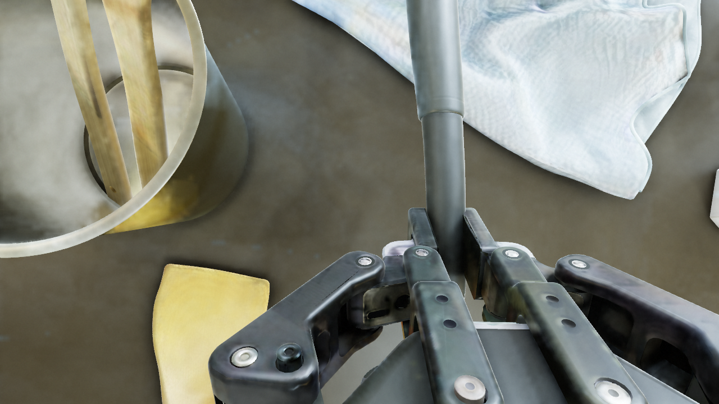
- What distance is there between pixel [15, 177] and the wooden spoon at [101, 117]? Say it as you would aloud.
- six centimetres
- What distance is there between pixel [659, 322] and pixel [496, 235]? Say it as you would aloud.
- twenty-four centimetres
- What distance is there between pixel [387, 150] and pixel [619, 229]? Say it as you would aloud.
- twenty-two centimetres
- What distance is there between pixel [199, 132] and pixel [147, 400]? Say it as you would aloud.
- twenty-four centimetres
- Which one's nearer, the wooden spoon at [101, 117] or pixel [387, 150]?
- the wooden spoon at [101, 117]
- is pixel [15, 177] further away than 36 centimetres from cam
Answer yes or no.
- no
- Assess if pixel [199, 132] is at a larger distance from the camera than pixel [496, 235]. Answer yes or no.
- no
